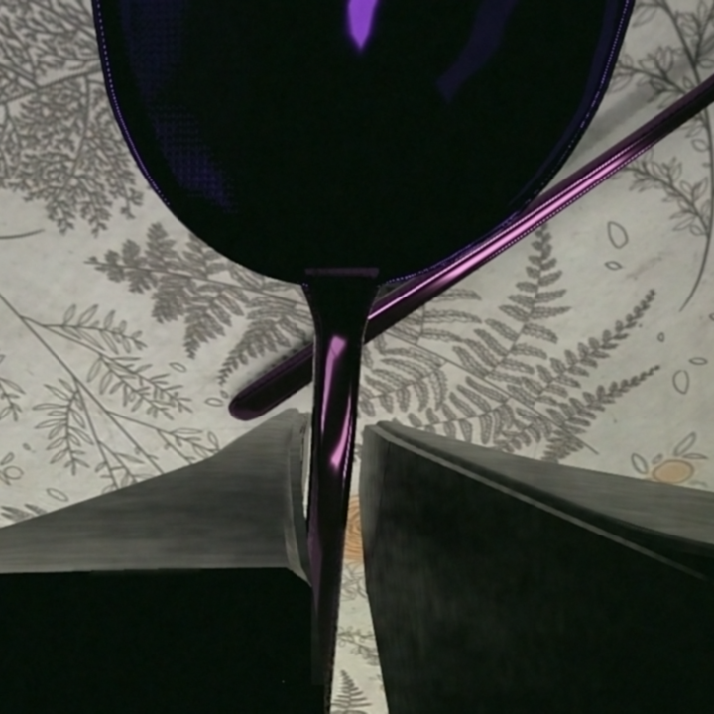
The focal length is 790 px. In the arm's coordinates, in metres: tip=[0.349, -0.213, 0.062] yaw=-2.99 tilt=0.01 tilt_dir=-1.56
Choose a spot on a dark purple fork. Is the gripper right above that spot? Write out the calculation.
Dark purple fork: at (607, 164)
Where the gripper would land: (294, 51)
Offset right in the image ≈ 0.067 m
Offset up in the image ≈ -0.019 m
Image right, in the arm's axes = (cos(yaw), sin(yaw)) = (cos(-2.99), sin(-2.99)) = (-0.989, -0.151)
Image up, in the arm's axes = (-sin(yaw), cos(yaw)) = (0.151, -0.989)
Move = offset right × image right + offset up × image up = 0.067 × (-0.989, -0.151) + (-0.019) × (0.151, -0.989) = (-0.069, 0.009) m
Target = tip + move = (0.349, -0.213) + (-0.069, 0.009) = (0.280, -0.204) m
Length of the move = √((-0.069)² + 0.009²) = 0.070 m
Lined up (within 0.02 m)? 0.070 ≥ 0.02, so no
